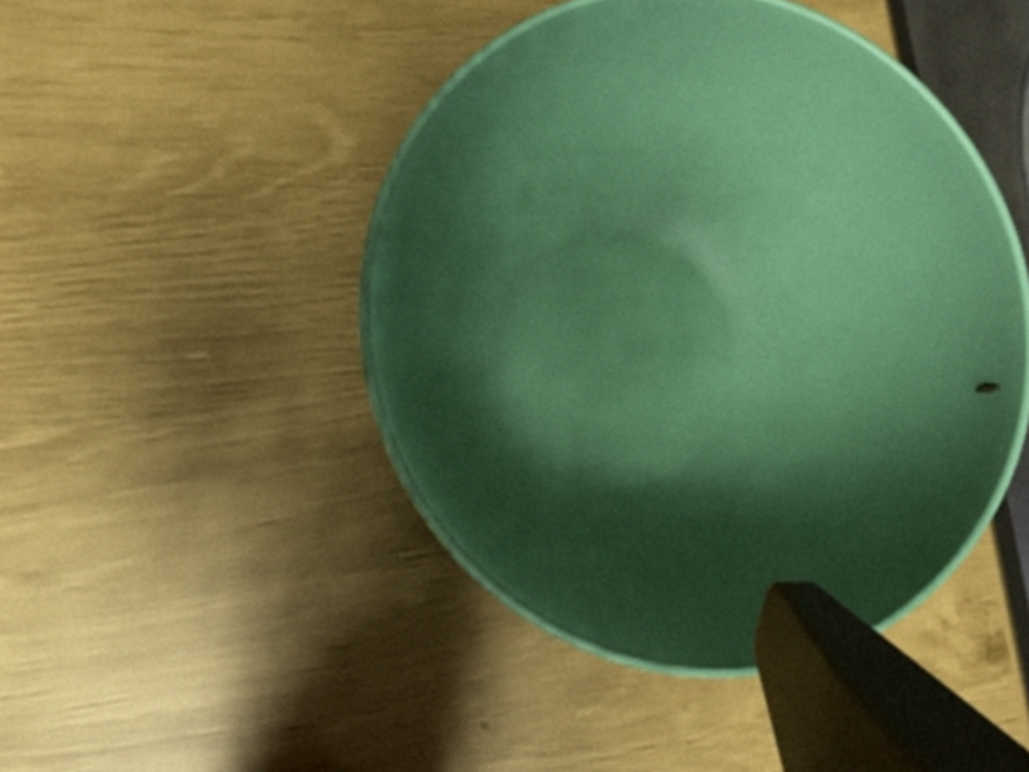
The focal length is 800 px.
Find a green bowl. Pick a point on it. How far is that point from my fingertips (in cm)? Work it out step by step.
Where the fingertips would meet: at (353, 616), depth ≈ 8.4 cm
Green bowl: at (585, 420), depth ≈ 22.8 cm
Ahead = object depth - fingertip depth = 22.8 - 8.4 = 14.4 cm
Right of the fingertips ≈ 5.0 cm
Down from the fingertips ≈ -1.4 cm
Distance = sqrt(ahead^2 + right^2 + down^2) = sqrt(14.4^2 + 5.0^2 + (-1.4)^2) = 15.3 cm
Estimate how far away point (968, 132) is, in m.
0.27
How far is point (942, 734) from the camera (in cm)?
6.0
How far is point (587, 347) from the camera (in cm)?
23.1
